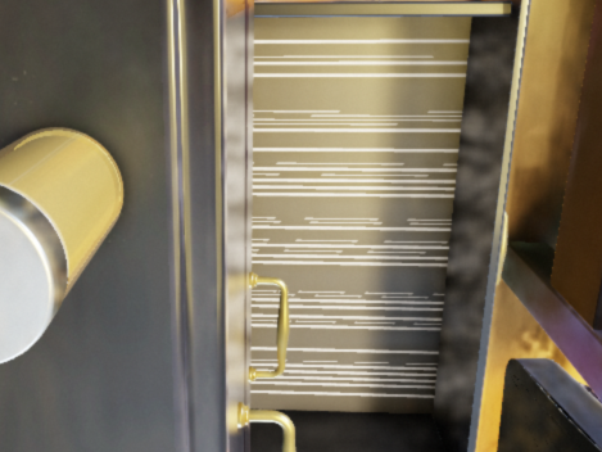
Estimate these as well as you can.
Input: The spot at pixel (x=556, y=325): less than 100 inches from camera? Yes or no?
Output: Yes
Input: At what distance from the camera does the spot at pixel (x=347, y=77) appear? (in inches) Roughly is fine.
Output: The camera is 33 inches from the spot at pixel (x=347, y=77).
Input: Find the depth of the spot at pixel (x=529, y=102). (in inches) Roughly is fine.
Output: 57 inches from the camera.
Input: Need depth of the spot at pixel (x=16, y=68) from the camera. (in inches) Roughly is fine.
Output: It's roughly 9 inches from the lens.
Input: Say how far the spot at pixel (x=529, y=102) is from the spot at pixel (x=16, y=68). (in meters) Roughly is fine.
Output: They're about 1.34 meters apart.
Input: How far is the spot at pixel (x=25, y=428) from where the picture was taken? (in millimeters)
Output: The spot at pixel (x=25, y=428) sits about 272 millimeters away.
